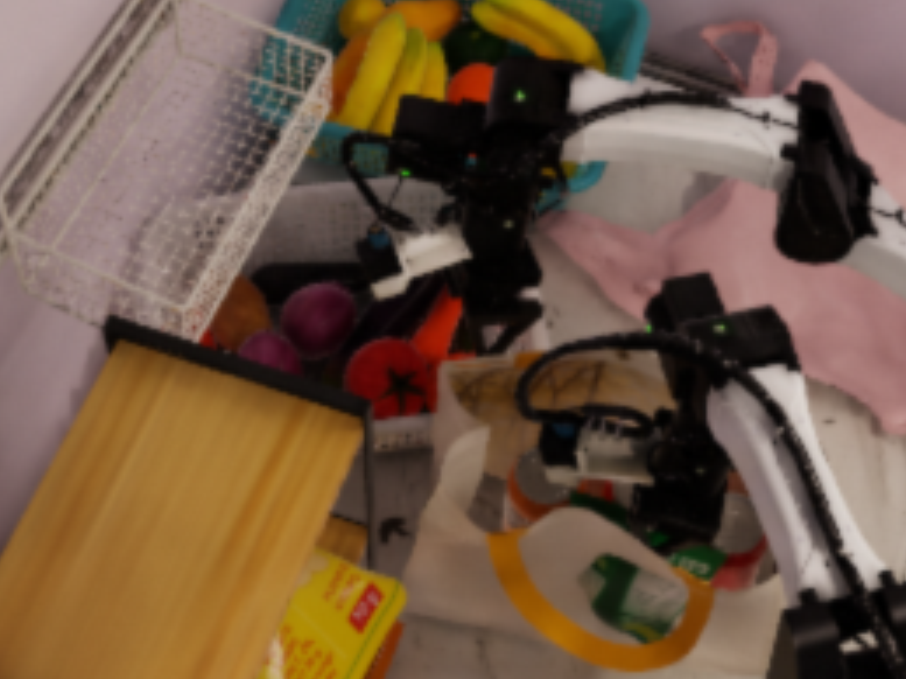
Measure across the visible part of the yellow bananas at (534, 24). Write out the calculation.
Actual size ≈ 13.7 cm
Endpoints: (485, 0), (604, 60)
Size in pixels = √((604 - 485)² + (60 - 0)²) = 133 px
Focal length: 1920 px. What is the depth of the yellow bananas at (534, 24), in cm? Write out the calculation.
Distance from the camera = focal length × actual size / size in pixels = 1920 × 13.7 / 133 = 197.8 cm
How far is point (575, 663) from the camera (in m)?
1.63
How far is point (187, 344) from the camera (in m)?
1.37
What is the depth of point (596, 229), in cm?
185.0
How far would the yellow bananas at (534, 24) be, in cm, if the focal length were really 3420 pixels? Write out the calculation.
Distance from the camera = focal length × actual size / size in pixels = 3420 × 13.7 / 133 = 352.3 cm
